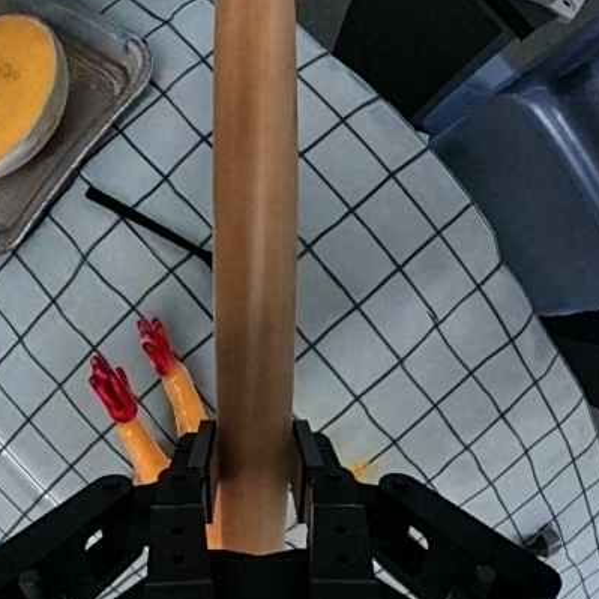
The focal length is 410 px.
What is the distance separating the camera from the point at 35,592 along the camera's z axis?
54 millimetres

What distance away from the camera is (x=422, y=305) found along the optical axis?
265 mm

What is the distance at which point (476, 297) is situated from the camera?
0.265 meters

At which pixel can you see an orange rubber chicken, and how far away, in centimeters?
(119, 391), 17.2 centimeters

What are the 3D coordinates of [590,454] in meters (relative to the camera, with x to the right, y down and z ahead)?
(0.263, 0.120, 0.284)

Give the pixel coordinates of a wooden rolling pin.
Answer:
(260, 263)

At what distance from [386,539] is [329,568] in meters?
0.044

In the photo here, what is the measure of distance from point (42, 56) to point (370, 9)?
13.45 inches

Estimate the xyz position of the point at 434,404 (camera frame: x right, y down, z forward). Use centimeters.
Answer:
(9.5, 7.0, 26.9)

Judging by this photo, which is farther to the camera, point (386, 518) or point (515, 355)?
point (515, 355)

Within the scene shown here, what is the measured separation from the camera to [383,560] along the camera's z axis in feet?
0.322

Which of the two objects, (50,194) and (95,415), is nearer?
(50,194)

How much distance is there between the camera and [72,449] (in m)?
0.242

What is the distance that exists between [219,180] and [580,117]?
0.369 m

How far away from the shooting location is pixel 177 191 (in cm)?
24.4

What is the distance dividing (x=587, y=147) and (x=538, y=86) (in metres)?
0.073

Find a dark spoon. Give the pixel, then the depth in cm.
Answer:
(93, 194), 23.3 cm

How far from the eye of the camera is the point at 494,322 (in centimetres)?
26.5

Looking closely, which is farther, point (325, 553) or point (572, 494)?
point (572, 494)

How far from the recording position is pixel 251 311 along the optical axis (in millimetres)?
121
